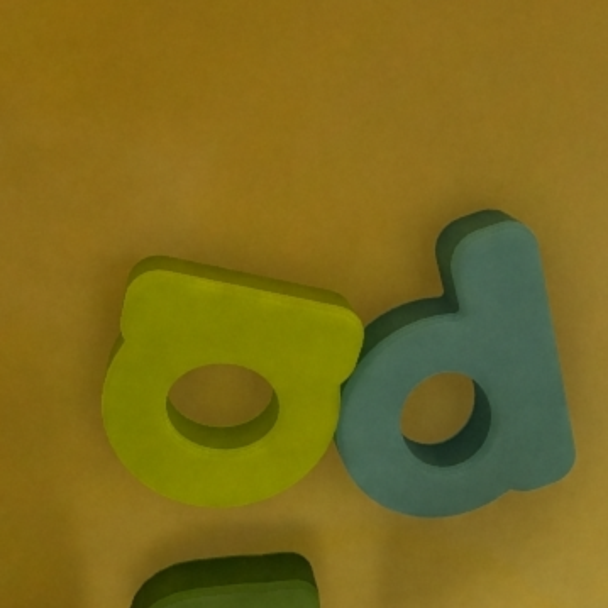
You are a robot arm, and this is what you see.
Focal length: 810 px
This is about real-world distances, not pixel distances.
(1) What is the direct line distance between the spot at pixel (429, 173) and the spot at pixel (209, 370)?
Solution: About 30 millimeters.
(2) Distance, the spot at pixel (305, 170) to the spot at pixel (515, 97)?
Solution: About 21 millimeters.
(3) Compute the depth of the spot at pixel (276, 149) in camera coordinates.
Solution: About 78 millimeters.
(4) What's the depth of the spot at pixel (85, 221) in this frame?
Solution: About 78 millimeters.
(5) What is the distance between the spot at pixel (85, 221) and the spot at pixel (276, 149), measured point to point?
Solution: About 20 millimeters.
